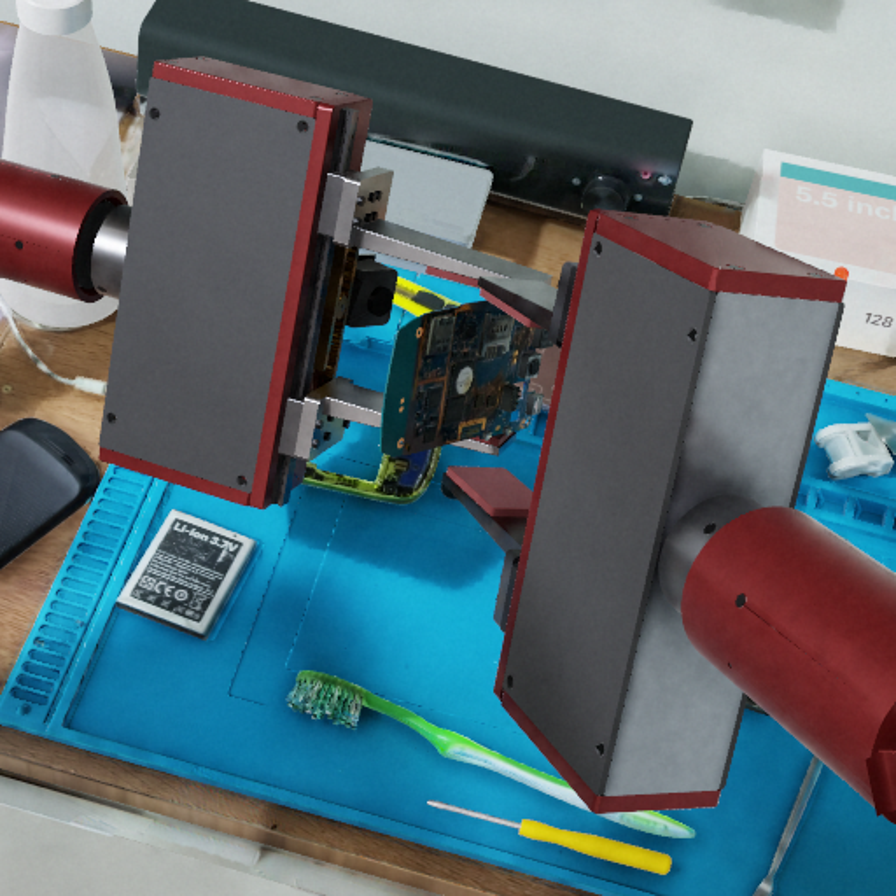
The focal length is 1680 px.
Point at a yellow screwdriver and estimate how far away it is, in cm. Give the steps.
Pixel: (529, 826)
Edge pixels: (428, 801), (669, 866)
Span in pixels = √((669 − 428)² + (866 − 801)²) = 250 px
True span ≈ 10.3 cm
Depth = focal length × true span ÷ span in pixels = 1680 × 10.3 ÷ 250 = 69.2 cm
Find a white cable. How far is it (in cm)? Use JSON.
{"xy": [76, 382], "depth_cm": 81.8}
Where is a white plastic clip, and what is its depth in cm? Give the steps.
Pixel: (840, 443)
Edge pixels: (852, 423), (868, 475)
Span in pixels = √((868 − 852)² + (475 − 423)²) = 54 px
True span ≈ 2.8 cm
Depth = focal length × true span ÷ span in pixels = 1680 × 2.8 ÷ 54 = 87.1 cm
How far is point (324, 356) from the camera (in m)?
0.655
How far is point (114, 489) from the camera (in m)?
0.783
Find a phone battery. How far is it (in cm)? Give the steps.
Pixel: (188, 576)
Edge pixels: (145, 552), (229, 596)
Span in pixels = √((229 − 145)² + (596 − 552)²) = 95 px
True span ≈ 4.4 cm
Depth = focal length × true span ÷ span in pixels = 1680 × 4.4 ÷ 95 = 77.8 cm
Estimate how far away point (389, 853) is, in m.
0.694
